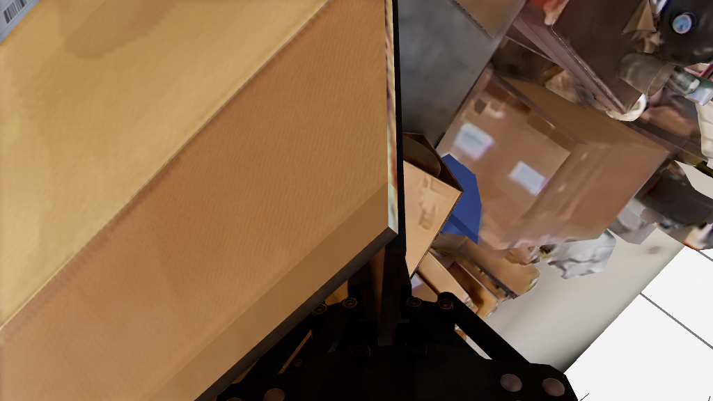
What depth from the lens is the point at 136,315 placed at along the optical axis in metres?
0.102

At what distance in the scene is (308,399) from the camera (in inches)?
4.76

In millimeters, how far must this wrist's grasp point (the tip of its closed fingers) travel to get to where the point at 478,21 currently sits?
711

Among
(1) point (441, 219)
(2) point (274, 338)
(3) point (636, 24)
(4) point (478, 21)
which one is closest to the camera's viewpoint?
(2) point (274, 338)

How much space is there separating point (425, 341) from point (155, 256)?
0.299 feet

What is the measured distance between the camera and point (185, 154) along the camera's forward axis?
0.113 meters

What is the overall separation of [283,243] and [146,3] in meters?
0.097

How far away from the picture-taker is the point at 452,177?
2.494 feet

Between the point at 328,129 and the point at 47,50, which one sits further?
the point at 47,50

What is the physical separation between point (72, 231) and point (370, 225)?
8.4 centimetres

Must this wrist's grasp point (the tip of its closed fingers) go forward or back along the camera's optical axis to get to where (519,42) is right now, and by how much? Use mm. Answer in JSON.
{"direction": "forward", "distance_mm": 1276}

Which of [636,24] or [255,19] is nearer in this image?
[255,19]

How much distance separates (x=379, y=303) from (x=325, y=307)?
0.077 feet

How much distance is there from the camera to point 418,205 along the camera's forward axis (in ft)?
2.441

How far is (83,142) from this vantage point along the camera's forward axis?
13.4cm

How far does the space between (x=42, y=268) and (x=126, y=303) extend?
36 millimetres

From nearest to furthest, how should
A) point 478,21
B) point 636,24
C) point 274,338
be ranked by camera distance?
point 274,338
point 478,21
point 636,24

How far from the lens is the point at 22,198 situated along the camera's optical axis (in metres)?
0.137

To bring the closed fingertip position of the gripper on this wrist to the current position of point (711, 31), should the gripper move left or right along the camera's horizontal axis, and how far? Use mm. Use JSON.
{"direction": "right", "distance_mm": 683}

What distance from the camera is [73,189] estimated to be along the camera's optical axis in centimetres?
12.9

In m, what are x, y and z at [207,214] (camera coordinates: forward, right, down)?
(0.103, -0.032, 0.003)

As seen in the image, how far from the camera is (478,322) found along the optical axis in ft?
0.479

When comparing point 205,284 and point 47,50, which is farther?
point 47,50

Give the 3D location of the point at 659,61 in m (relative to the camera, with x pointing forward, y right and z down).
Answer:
(1.032, 0.652, -0.299)

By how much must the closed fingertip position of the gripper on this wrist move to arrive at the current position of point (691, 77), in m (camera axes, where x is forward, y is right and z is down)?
(0.903, 0.752, -0.303)

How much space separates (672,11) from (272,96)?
116.5 cm

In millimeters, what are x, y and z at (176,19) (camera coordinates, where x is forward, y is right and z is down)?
(135, -50, -51)
